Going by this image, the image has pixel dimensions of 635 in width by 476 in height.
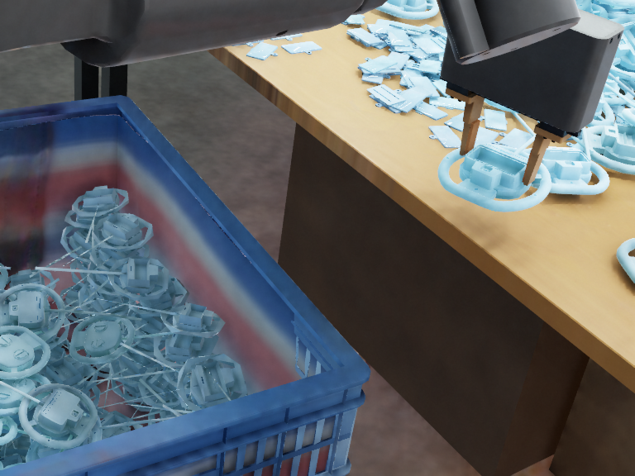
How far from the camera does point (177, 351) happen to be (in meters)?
1.528

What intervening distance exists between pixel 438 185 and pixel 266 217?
135.2cm

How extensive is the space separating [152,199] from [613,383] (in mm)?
839

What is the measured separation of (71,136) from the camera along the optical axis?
5.840 ft

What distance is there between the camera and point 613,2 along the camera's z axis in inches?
49.42

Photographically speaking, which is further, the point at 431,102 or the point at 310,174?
the point at 310,174

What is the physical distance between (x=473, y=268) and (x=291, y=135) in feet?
3.860

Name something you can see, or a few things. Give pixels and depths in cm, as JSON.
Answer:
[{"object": "blue plastic wheel", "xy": [50, 411], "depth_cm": 131.7}, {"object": "blue wheel housing", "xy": [489, 167], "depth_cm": 91.5}]

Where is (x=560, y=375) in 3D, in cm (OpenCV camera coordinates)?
(40.5, 22.9, 165.4)

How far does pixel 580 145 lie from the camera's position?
1129 mm

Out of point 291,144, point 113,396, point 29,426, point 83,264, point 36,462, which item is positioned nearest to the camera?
point 36,462

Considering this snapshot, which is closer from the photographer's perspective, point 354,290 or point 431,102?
point 431,102

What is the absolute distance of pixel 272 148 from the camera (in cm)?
263.4

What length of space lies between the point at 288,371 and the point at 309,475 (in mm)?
173

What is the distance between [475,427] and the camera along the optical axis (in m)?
1.720

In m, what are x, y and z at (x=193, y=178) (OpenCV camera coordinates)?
(-0.199, -0.096, 1.600)

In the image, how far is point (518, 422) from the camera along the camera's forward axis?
165.5 cm

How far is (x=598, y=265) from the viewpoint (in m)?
0.926
